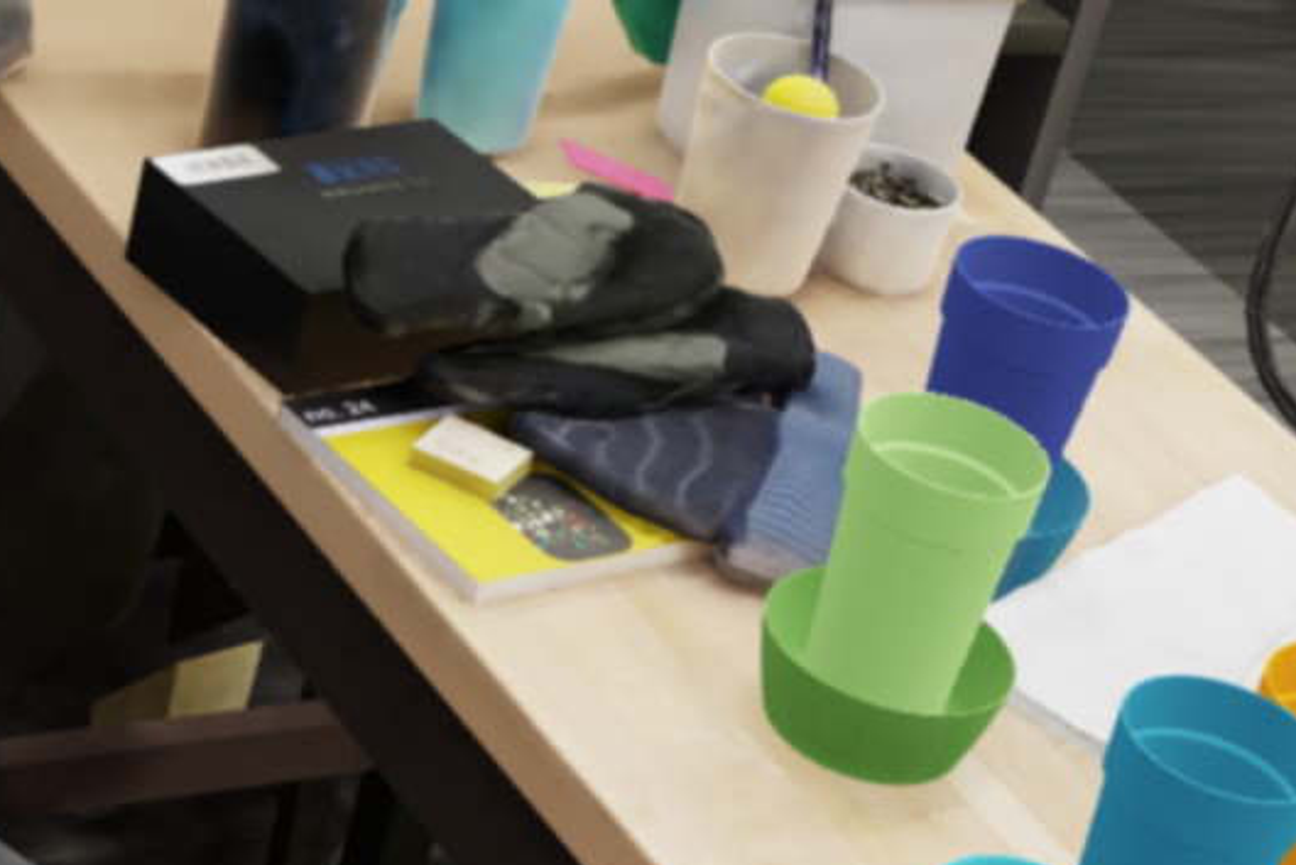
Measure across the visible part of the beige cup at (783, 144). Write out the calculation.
Physical size ≈ 9.0 cm
Edge pixels: (698, 106), (849, 174)
Size in pixels = √((849 - 698)² + (174 - 106)²) = 166 px
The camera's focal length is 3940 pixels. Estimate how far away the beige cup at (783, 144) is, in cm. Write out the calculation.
Depth = focal length × physical size / size in pixels = 3940 × 9.0 / 166 = 213.6 cm
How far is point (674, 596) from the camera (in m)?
1.876
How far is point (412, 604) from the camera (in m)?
1.832
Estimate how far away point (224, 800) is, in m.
3.384
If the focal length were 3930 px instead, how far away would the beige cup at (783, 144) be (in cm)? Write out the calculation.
Depth = focal length × physical size / size in pixels = 3930 × 9.0 / 166 = 213.1 cm
